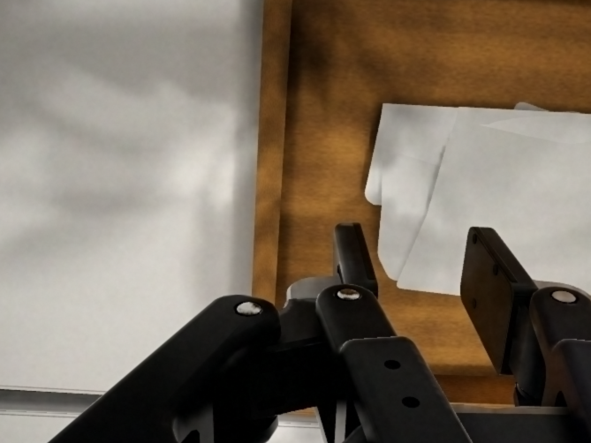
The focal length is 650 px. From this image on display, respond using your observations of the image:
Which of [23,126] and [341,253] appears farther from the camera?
[23,126]

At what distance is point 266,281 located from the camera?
0.219 meters

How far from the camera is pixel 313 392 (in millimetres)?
124

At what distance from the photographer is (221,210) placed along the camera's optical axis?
0.772ft

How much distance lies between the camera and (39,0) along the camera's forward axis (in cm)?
20.6

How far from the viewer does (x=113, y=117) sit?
221 millimetres

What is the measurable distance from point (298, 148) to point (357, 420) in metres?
0.129

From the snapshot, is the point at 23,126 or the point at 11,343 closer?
the point at 23,126

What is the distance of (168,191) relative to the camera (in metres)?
0.232

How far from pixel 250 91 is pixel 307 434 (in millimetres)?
147

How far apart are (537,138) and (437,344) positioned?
8.8 cm

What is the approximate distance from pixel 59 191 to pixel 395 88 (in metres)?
0.122

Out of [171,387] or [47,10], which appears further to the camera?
[47,10]

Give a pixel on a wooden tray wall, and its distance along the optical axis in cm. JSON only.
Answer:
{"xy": [272, 85], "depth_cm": 19.3}

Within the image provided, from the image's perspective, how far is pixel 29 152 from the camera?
22.6cm

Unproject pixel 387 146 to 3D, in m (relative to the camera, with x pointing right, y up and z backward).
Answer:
(0.030, 0.025, -0.213)

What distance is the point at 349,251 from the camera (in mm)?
150

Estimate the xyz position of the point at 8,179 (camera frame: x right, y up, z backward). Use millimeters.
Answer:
(-101, 15, -229)
